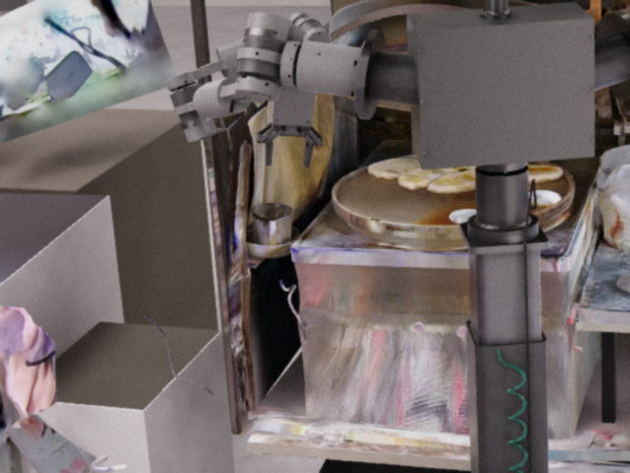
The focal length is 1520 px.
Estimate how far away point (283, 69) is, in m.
2.812
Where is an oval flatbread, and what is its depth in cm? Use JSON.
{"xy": [469, 184], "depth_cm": 367.0}
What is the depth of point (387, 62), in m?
2.770
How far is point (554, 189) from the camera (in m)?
3.653
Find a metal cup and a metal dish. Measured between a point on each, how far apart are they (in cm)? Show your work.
Metal cup: pixel (267, 228), depth ≈ 351.4 cm
Metal dish: pixel (261, 249), depth ≈ 352.6 cm
Difference in the image plane ≈ 5.2 cm
Depth difference = 352.6 - 351.4 = 1.2 cm
Total distance = √(difference in the image plane² + depth difference²) = √(5.2² + 1.2²) = 5.3 cm
